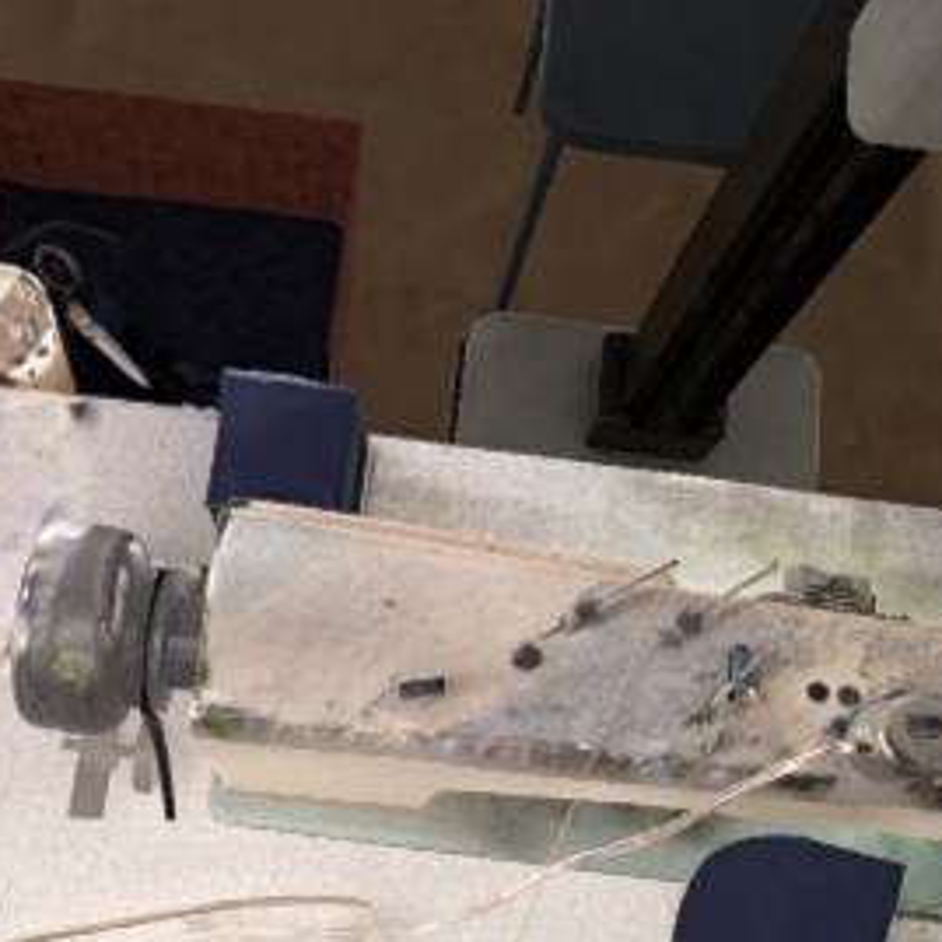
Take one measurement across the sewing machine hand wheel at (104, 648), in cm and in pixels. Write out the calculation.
Real span: about 10.7 cm
Endpoints: (92, 735), (121, 529)
Apparent span = sqrt((121 - 92)^2 + (735 - 529)^2) = 208 px
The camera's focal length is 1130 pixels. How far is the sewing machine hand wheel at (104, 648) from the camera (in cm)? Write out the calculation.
Depth = focal length * real span / apparent span = 1130 * 10.7 / 208 = 58.1 cm
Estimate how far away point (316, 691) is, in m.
0.531
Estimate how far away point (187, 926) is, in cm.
74.0
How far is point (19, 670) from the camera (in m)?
0.555
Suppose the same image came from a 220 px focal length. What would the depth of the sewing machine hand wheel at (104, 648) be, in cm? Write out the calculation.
Depth = focal length * real span / apparent span = 220 * 10.7 / 208 = 11.3 cm
